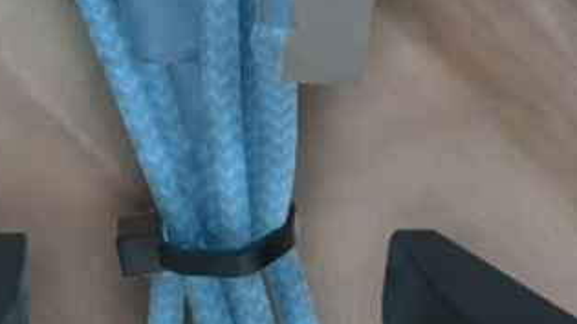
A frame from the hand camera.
**Is the spot at pixel <330, 74> out past 5.7 cm from the camera? Return a boolean.**
true

**Tell me how far into the scene the spot at pixel <273, 141> sits, measured from the camera. Roughly is fine. Use a full sentence.**
The estimated depth of the spot at pixel <273, 141> from the camera is 11 cm.

**how far away is the spot at pixel <277, 323> from the spot at pixel <21, 22>
Roughly is fine. Use a full sentence.**
A string stretched from the spot at pixel <21, 22> to the spot at pixel <277, 323> would measure 4 cm.

**How far does the spot at pixel <32, 116> lie from the point of view of this shot? Roughly is fine. Use a full sentence.**
The spot at pixel <32, 116> appears at a camera distance of 12 cm.

